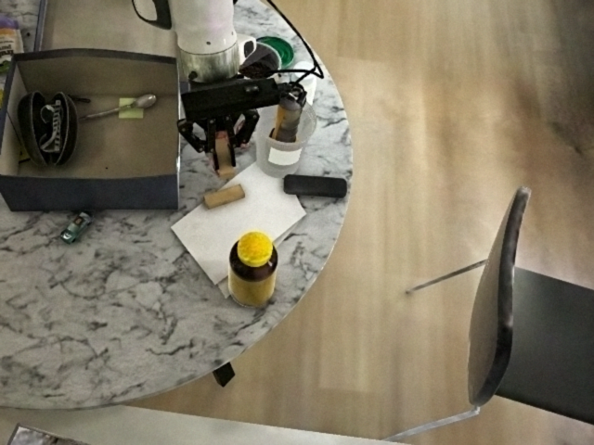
From the lens, the yellow container at (x=244, y=283) is about 107 cm away.
Along the camera's viewing axis, the green toy car at (x=82, y=221) is 118 cm out.
The camera's distance to the grey chair at (x=542, y=317) comes out to 150 cm.
Pixel (x=7, y=238) is at a depth of 117 cm.
When pixel (x=249, y=150) and pixel (x=557, y=247) are compared by camera distance, the farther is pixel (x=557, y=247).
